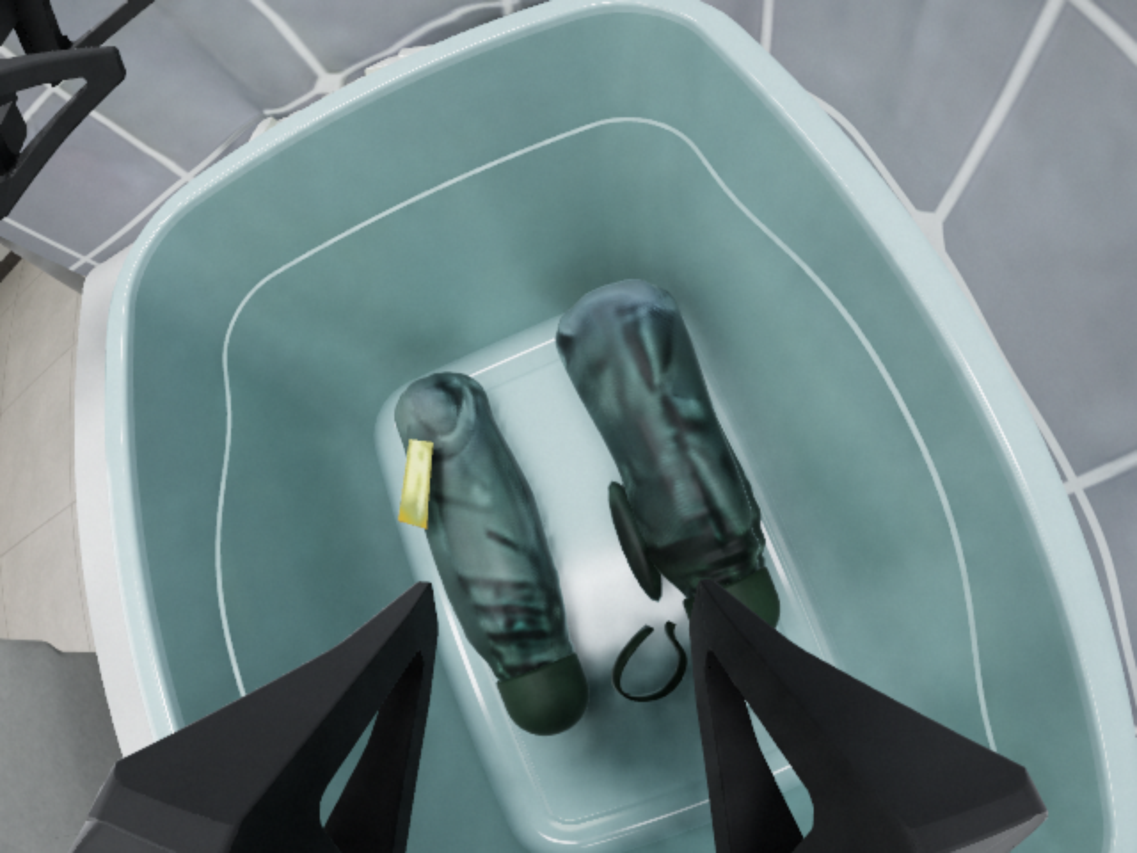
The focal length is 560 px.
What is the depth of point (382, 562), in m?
0.25
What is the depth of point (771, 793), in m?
0.08
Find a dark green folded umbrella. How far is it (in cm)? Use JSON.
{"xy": [628, 398], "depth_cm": 23.9}
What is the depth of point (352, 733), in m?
0.07
